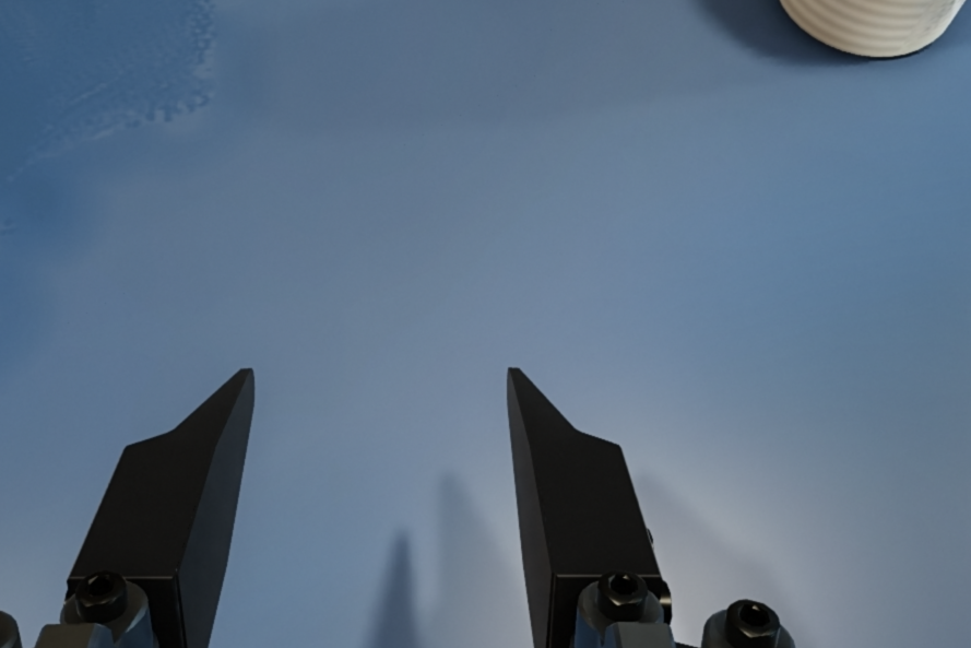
What's the approach distance from the fingertips to the spot at pixel (887,58)?
a: 0.219 metres b: 0.152 metres c: 0.454 metres d: 0.316 metres
b
Straight-line distance, gripper fingertips to the spot at pixel (791,153)?
a: 0.169 metres b: 0.705 metres c: 0.345 metres d: 1.441 metres
a
sideways move needed to align with the spot at pixel (887,58)?
a: left: 0.148 metres b: right: 0.148 metres
b
Vertically, in the gripper's view, how far is the spot at pixel (887,58) from the jaws' center line?
a: up: 0.020 metres b: down: 0.020 metres
a
